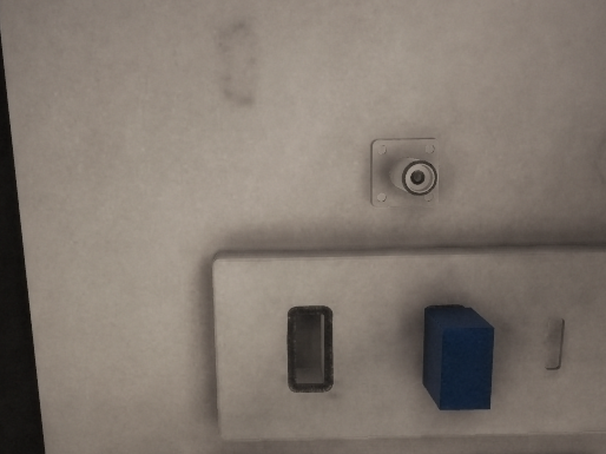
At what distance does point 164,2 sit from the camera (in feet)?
0.485

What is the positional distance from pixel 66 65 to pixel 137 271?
5.6 centimetres

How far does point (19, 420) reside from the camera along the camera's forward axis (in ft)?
0.558

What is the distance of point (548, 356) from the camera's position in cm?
16.1

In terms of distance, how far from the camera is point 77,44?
0.486 feet

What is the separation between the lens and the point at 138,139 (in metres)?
0.153

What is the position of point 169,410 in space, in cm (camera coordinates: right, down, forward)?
(-3.8, 5.2, 16.6)

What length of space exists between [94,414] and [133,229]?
0.180ft

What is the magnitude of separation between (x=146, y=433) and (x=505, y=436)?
10.3 centimetres

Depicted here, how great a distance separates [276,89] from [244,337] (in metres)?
0.065

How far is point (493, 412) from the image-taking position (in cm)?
16.1

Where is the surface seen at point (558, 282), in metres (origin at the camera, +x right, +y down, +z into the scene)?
(0.066, 0.014, 0.156)

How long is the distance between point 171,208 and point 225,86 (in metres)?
0.034

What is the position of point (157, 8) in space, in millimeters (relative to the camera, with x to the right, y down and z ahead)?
(-36, -54, 148)

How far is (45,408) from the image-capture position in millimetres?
163

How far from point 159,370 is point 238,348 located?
0.026 m

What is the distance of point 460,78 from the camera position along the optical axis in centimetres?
15.5

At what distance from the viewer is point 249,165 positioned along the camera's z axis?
156 mm
